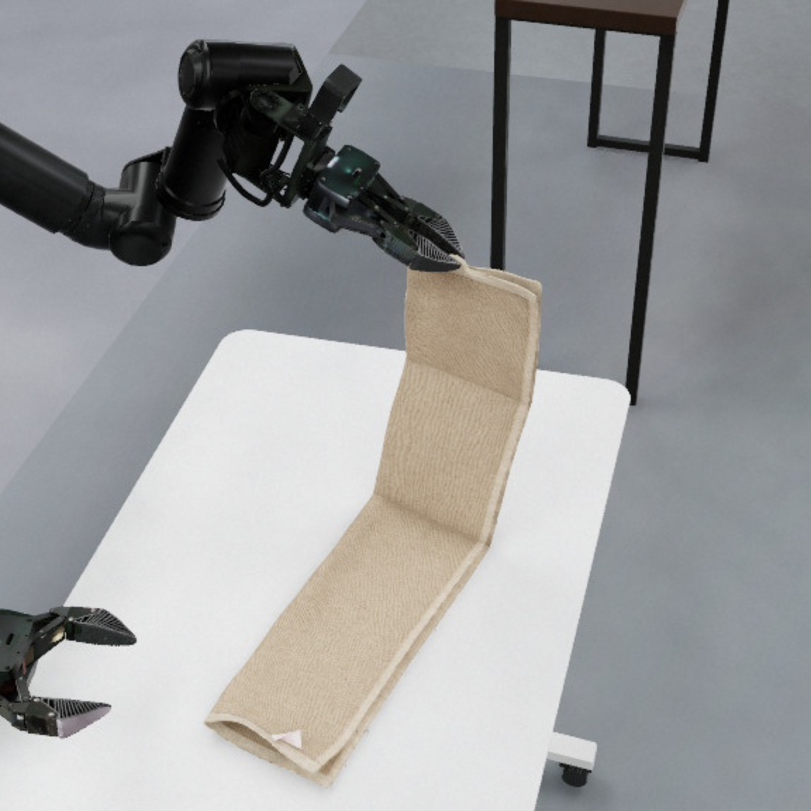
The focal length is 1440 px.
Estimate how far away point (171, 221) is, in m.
1.748
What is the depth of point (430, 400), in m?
1.729
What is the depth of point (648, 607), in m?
2.737
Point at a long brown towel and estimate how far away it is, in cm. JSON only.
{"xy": [470, 451], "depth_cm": 172.8}
